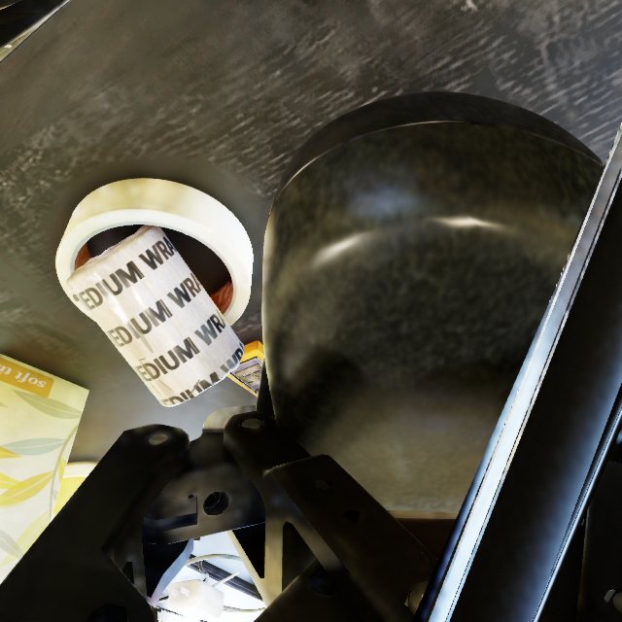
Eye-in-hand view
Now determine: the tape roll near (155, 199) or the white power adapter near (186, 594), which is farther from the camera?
the white power adapter
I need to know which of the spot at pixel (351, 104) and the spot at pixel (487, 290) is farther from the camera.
the spot at pixel (351, 104)
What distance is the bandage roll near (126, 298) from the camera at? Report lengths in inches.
10.0in
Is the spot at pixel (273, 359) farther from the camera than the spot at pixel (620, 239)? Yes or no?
yes
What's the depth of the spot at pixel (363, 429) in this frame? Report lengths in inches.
4.1in
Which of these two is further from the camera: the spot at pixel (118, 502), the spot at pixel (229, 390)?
the spot at pixel (229, 390)
